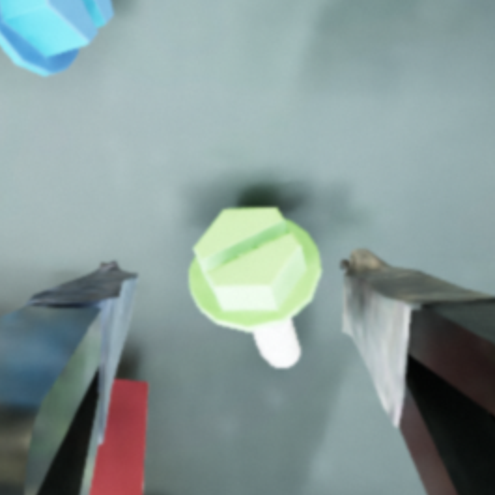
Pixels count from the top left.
Q1. How far away from the viewer does the green screw @ [234, 260] sit, in cm?
A1. Roughly 20.9 cm.

Q2. What width must the gripper clear to close on the green screw @ [234, 260], in cm?
A2. Roughly 3.1 cm.

